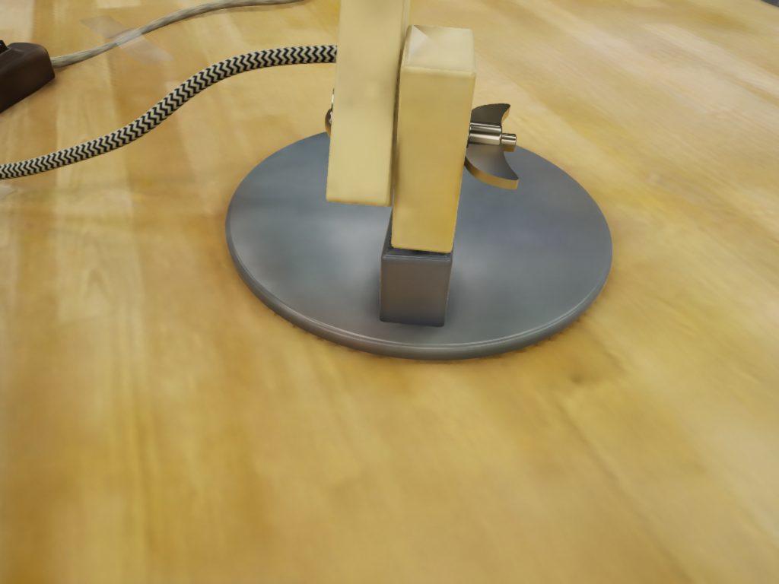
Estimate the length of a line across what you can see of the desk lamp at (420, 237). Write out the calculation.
Actual span: about 8.3 cm
Endpoints: (357, 350), (495, 103)
Apparent span = sqrt((495 - 357)^2 + (350 - 103)^2) = 283 px
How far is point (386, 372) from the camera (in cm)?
18.4
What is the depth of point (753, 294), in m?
0.220
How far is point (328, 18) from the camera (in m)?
0.415
